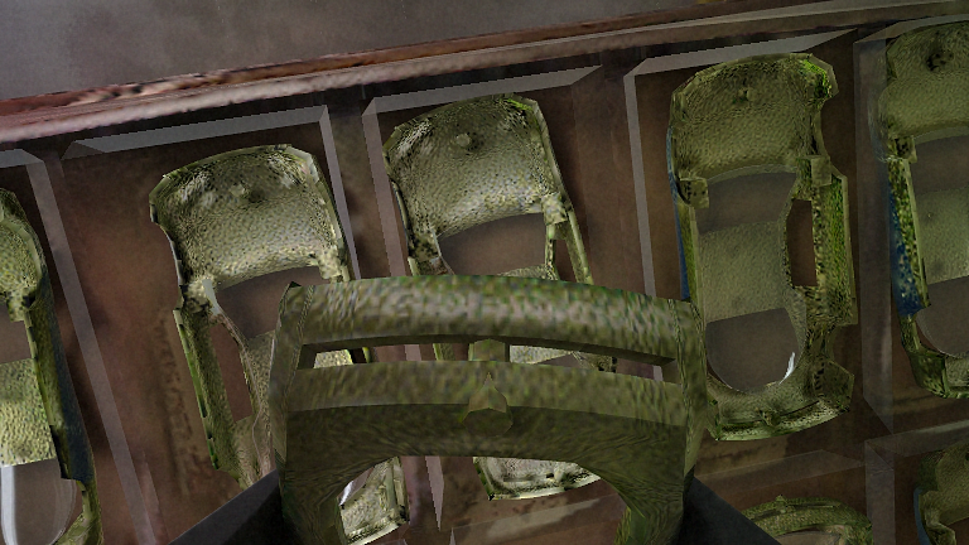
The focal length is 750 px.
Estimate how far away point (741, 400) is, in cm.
26.7
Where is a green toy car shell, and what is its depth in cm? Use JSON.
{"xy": [776, 361], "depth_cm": 26.6}
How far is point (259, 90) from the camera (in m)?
0.20
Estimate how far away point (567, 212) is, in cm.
23.5
